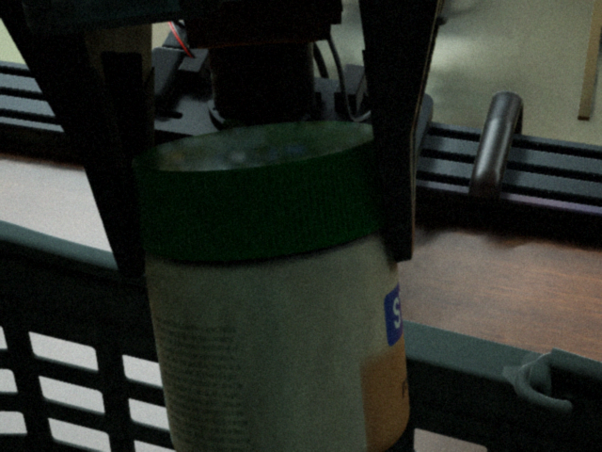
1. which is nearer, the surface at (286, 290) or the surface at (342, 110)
surface at (286, 290)
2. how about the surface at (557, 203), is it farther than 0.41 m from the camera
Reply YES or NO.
YES
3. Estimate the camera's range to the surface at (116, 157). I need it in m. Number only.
0.402
